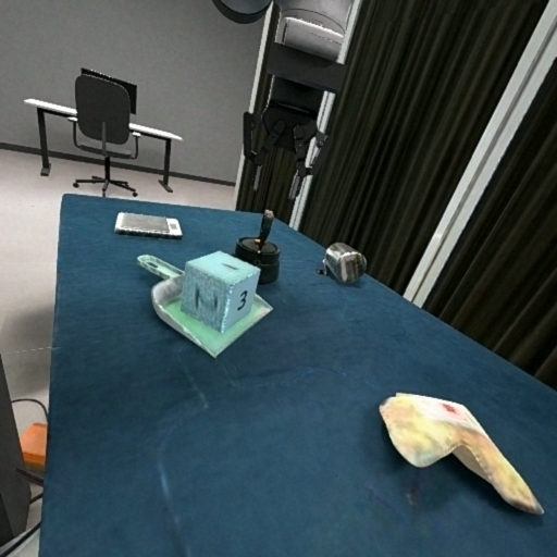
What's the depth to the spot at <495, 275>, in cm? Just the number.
65.1
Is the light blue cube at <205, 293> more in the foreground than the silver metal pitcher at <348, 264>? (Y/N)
Y
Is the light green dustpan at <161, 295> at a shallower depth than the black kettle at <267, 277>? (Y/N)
Y
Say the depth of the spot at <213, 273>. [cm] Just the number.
32.1
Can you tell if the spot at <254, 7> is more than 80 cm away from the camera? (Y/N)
N
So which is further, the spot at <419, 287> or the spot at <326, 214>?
spot at <326, 214>
